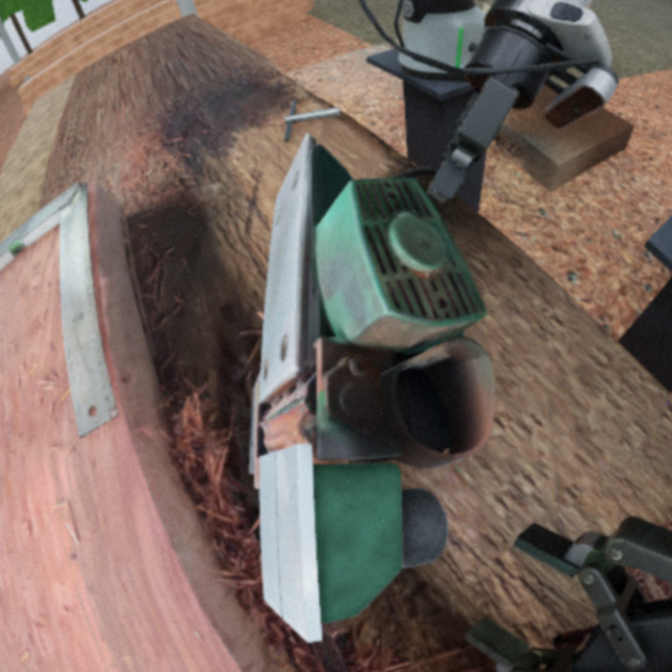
Let me know the depth of the green electric hand planer @ (x=334, y=542).
Options: 7 in | 2 in | 4 in
Answer: 7 in
how far away is the large reddish wooden plank @ (x=28, y=510) from the green electric hand planer @ (x=334, y=542)
Options: 11 in | 20 in | 38 in
Answer: 11 in
Does the large reddish wooden plank @ (x=28, y=510) lie farther from the camera than pixel (x=346, y=394)?
Options: No | Yes
Answer: Yes
Work out whether pixel (x=331, y=440) or pixel (x=440, y=405) is the more distant one.
Options: pixel (x=331, y=440) | pixel (x=440, y=405)
Answer: pixel (x=440, y=405)
